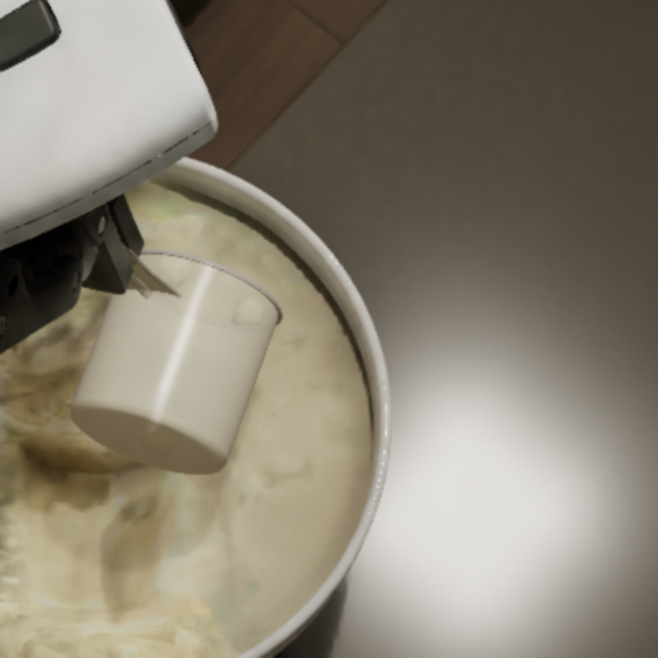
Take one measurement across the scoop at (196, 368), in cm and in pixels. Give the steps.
Real size ≈ 4.5 cm
Edges: (96, 336), (254, 387)
Size in the image = sqrt((254 - 96)^2 + (387 - 336)^2) = 166 px
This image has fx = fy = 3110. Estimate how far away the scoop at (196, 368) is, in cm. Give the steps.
Distance = focal length * real size / size in the image = 3110 * 4.5 / 166 = 84.3 cm
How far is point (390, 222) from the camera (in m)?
0.96
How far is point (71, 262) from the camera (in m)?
0.76
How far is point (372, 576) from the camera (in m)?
0.93
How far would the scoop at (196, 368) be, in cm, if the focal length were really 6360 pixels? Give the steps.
Distance = focal length * real size / size in the image = 6360 * 4.5 / 166 = 172.4 cm
